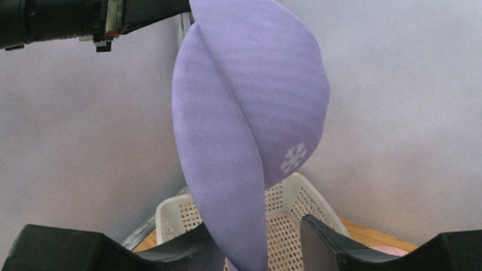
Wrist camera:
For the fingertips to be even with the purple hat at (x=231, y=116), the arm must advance 2.0 centimeters.
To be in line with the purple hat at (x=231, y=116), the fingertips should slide 1.8 centimeters left.
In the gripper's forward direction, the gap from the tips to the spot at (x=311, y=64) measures 7.1 centimeters.
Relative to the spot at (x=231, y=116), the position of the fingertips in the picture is lower.
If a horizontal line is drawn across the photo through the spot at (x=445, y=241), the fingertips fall above it.
